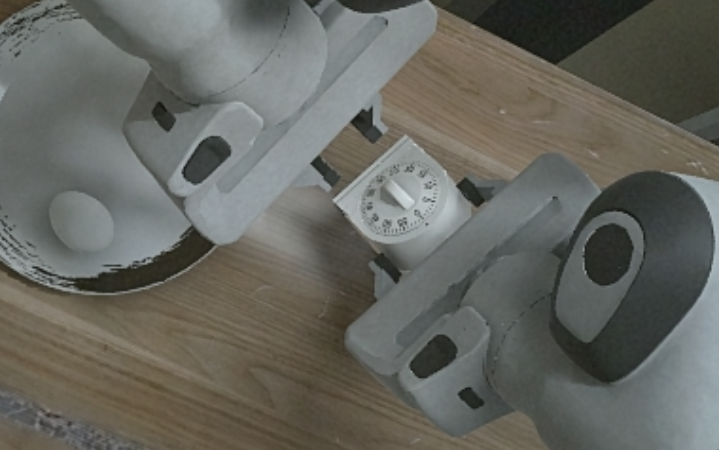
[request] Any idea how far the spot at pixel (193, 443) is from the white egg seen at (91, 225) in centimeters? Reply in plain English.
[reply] roughly 19.7cm
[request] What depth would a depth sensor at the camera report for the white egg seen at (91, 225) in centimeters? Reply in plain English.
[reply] About 75.6cm from the camera.
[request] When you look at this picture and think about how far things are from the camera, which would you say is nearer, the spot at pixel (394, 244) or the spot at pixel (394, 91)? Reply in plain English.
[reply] The spot at pixel (394, 244) is closer.
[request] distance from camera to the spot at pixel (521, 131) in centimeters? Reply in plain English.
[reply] Approximately 90.1cm.
